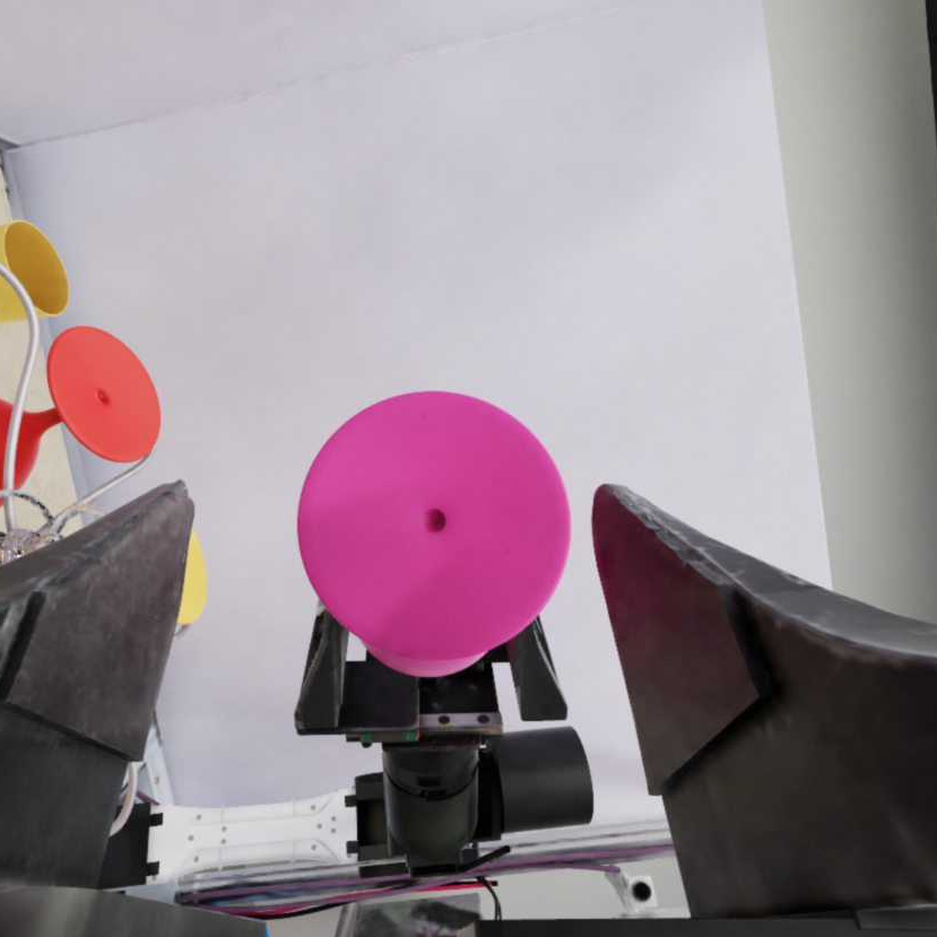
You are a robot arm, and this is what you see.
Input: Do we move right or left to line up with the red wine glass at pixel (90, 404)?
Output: left
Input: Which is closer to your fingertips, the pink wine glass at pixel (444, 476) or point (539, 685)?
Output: pink wine glass at pixel (444, 476)
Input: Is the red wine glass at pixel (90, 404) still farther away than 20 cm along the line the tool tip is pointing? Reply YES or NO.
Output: NO
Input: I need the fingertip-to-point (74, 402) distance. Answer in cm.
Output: 25.0
